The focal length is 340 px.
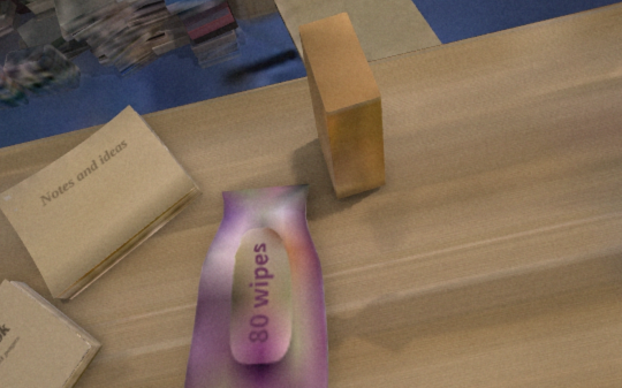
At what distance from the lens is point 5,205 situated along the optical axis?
0.412 m

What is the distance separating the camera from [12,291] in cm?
38.2

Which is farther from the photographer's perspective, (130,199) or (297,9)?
(297,9)

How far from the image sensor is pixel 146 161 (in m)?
0.415

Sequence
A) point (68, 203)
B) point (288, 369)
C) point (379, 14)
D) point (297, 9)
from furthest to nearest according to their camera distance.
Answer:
point (297, 9) > point (379, 14) > point (68, 203) > point (288, 369)

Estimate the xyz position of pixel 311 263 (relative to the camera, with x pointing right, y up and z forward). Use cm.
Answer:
(0.1, -6.2, 30.6)

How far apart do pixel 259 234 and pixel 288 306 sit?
71 mm

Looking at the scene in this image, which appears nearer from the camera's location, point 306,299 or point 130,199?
point 306,299

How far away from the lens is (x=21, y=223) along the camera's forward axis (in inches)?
15.93

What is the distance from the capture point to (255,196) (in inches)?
14.00

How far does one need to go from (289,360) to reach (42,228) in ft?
1.057

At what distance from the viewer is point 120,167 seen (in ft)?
1.369

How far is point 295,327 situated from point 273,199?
0.406 ft

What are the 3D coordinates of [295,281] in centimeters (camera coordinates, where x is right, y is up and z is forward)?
(-1.3, -7.6, 29.8)

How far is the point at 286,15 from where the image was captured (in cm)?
89.4

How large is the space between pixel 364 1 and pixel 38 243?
2.730 ft

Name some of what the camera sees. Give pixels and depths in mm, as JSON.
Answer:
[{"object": "cream softcover book", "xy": [95, 195], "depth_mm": 409}, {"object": "purple packet", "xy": [249, 264], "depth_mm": 310}, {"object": "tan rectangular block", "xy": [336, 90], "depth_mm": 242}]

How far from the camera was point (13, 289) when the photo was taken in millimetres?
383
